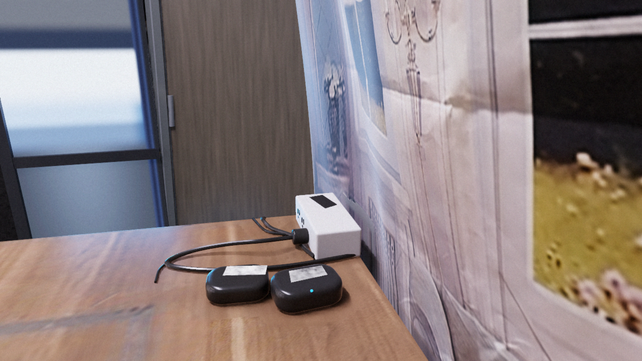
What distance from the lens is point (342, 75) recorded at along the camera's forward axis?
0.638 meters

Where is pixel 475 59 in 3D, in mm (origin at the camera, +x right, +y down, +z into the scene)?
(81, -63, 231)

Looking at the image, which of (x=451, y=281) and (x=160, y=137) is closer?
(x=451, y=281)

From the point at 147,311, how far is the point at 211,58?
55.01 inches

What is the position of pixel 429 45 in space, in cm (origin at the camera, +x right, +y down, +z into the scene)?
(6.6, -8.2, 27.1)

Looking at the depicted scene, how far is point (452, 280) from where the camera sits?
0.334 metres

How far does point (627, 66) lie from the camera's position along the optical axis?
0.155 metres

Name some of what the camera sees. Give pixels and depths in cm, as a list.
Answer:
- white electronic box (320, 217): 61.1 cm

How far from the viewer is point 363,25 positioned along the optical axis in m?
0.414

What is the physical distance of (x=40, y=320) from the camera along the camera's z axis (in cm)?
46.0

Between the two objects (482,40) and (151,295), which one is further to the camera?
(151,295)

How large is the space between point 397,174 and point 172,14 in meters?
1.509

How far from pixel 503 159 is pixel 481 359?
0.172 metres

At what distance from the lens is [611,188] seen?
175 millimetres

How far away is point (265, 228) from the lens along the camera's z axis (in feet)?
2.172

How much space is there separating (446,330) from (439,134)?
0.609 ft

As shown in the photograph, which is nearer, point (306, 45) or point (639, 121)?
point (639, 121)

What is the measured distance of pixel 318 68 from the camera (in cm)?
73.2
